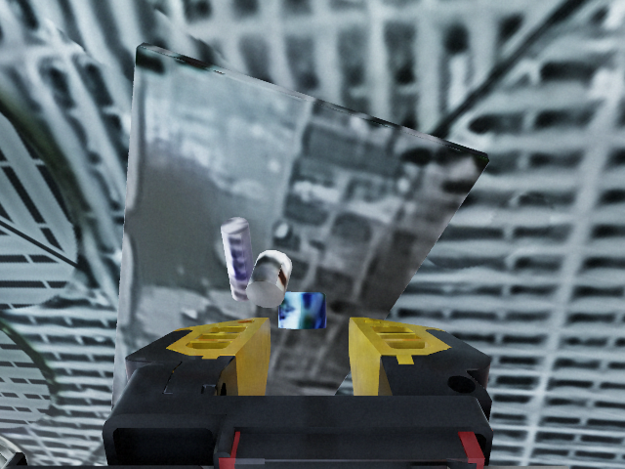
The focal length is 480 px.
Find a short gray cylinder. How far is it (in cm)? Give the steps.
Pixel: (275, 275)
Endpoints: (260, 306), (279, 251)
Size in pixels = √((279 - 260)² + (306 - 251)²) = 58 px
Actual size ≈ 2.1 cm
Depth = focal length × actual size / size in pixels = 480 × 2.1 / 58 = 17.4 cm
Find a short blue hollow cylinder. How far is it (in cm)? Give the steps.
Pixel: (294, 304)
Endpoints: (278, 310), (325, 310)
Size in pixels = 325 - 278 = 47 px
Actual size ≈ 1.7 cm
Depth = focal length × actual size / size in pixels = 480 × 1.7 / 47 = 17.4 cm
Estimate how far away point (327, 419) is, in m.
0.085
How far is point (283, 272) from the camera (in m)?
0.172
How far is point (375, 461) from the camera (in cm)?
7.9
